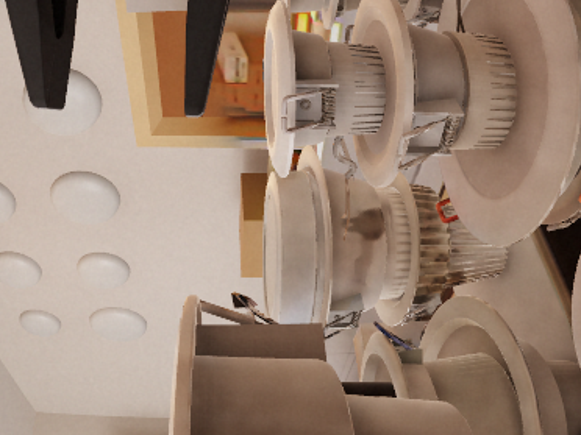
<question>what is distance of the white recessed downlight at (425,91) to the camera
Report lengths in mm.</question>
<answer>259 millimeters</answer>
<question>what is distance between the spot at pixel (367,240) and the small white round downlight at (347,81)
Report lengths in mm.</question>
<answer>195 millimeters</answer>
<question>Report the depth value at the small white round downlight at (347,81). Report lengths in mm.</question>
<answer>266 millimeters</answer>
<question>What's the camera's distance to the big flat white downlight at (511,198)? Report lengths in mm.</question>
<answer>280 millimeters</answer>
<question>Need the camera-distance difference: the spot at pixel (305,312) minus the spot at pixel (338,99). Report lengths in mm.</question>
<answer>163 millimeters</answer>
